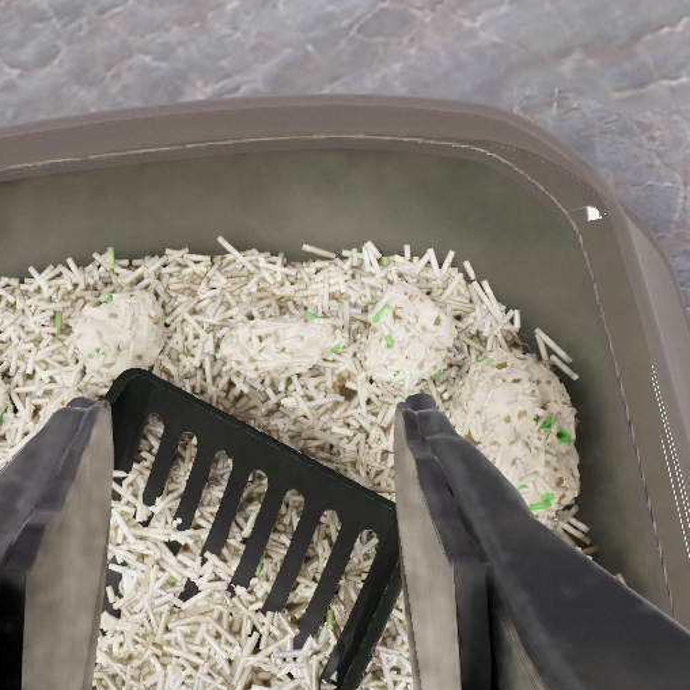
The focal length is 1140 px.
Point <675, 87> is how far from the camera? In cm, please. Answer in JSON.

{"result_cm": 40.0}

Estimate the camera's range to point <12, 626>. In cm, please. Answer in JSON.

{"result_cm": 9.2}

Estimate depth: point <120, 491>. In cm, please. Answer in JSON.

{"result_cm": 33.2}

